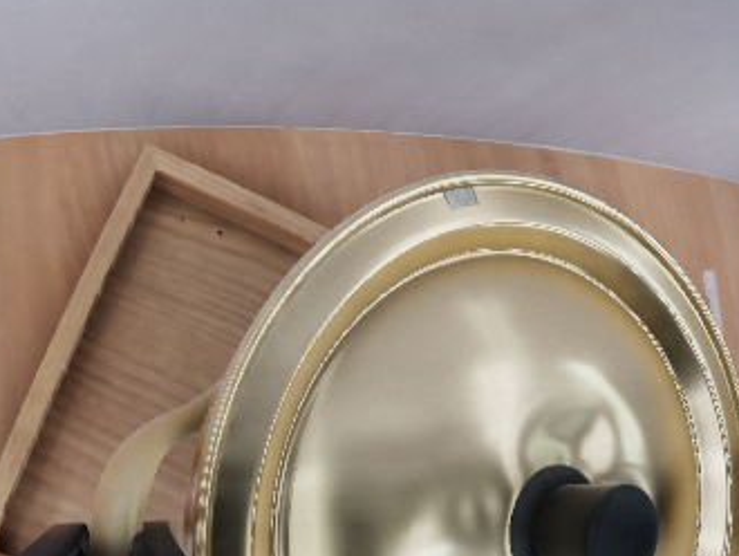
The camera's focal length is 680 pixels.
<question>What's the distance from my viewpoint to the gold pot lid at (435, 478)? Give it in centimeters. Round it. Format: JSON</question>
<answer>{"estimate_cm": 14}</answer>
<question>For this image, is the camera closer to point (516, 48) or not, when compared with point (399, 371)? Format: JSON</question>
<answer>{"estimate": false}</answer>
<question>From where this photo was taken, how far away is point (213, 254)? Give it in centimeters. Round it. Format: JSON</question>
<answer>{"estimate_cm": 24}</answer>
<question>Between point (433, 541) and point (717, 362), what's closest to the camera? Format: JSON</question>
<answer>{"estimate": "point (433, 541)"}</answer>
